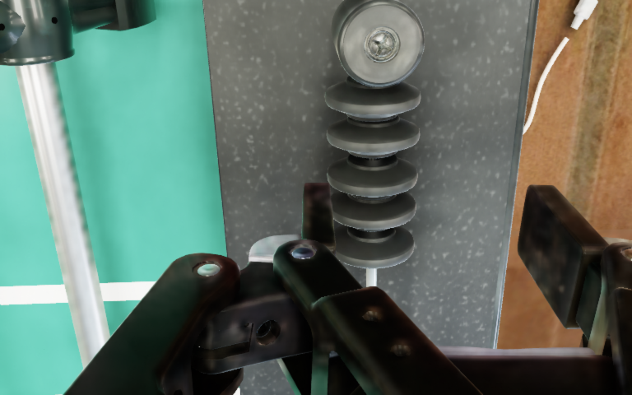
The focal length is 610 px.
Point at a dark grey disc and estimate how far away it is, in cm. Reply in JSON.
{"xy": [355, 180], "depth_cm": 20.2}
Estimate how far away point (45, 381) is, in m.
0.42
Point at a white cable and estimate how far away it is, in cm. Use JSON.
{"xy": [584, 13], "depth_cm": 102.9}
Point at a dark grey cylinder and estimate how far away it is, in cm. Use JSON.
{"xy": [370, 41], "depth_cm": 18.2}
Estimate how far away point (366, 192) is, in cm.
20.0
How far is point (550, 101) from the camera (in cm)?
111.3
